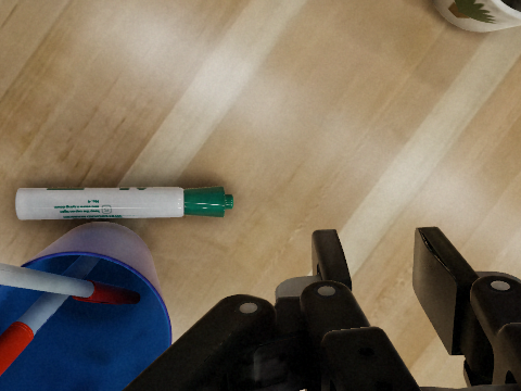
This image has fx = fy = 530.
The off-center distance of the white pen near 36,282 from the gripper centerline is five inches left.
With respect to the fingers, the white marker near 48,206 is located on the left.
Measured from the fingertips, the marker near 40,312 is six inches away.
